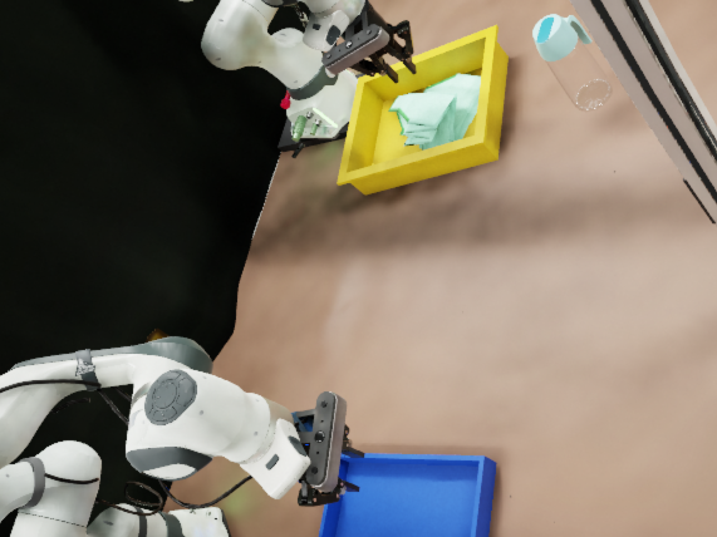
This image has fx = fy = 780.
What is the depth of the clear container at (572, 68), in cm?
128.1
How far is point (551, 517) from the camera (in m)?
1.134
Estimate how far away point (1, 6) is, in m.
1.457
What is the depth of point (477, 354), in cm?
134.1
